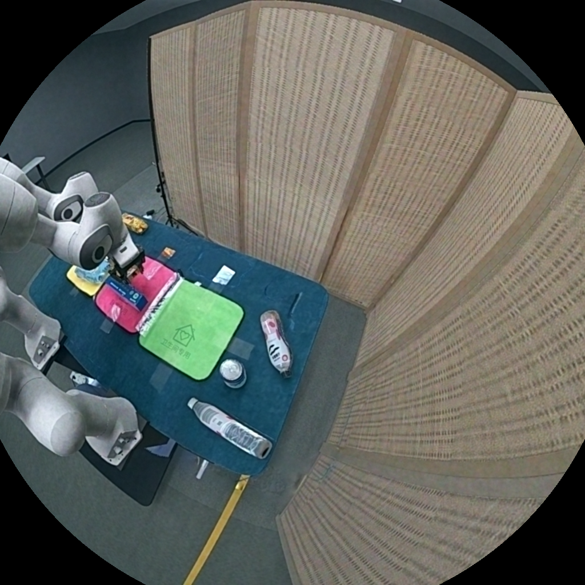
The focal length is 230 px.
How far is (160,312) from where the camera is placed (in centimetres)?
68.7

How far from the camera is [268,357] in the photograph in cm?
67.6

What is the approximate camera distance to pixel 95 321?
615 millimetres

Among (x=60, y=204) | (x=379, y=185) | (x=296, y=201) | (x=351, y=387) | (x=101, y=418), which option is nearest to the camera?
(x=101, y=418)

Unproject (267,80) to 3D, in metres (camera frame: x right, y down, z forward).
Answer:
(-0.099, -0.828, 0.602)

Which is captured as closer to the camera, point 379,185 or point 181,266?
point 181,266

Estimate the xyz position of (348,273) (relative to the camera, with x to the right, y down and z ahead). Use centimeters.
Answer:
(36.1, -12.4, 142.9)

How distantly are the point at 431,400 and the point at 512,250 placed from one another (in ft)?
1.471

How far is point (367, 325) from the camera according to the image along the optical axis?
1526 mm

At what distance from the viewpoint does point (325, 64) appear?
0.521 meters

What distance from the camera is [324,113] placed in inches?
27.65

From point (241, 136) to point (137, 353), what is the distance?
0.967 m

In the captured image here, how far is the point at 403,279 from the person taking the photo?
3.831 feet

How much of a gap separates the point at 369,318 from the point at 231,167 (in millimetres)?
1318

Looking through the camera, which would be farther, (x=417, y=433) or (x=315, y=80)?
(x=315, y=80)

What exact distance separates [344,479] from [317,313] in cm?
67.0

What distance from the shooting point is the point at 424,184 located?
793 millimetres
